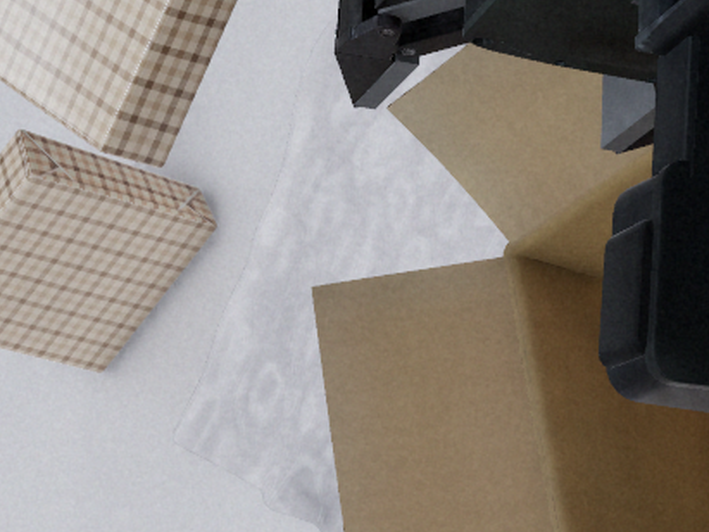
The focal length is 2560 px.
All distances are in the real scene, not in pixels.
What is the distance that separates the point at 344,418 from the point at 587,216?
0.347ft

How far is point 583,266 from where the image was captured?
0.886 meters

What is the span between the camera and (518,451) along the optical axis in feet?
2.749

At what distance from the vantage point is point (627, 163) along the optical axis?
2.738 feet

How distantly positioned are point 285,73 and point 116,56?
304 mm

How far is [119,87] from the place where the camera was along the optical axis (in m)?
0.872

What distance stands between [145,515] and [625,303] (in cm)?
68.4

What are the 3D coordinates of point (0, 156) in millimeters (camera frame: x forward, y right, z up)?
(1146, -158, 49)

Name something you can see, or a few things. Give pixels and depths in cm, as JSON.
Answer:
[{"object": "beige plaid box", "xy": [42, 285], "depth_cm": 117.5}]

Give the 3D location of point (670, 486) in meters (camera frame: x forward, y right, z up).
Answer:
(0.869, 0.107, -0.074)

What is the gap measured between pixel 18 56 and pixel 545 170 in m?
0.200

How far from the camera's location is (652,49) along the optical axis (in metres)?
0.540

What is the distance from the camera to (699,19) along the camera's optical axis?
20.51 inches

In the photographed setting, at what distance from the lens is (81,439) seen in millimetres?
1236

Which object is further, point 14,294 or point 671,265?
point 14,294

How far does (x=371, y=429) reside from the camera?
0.844 meters
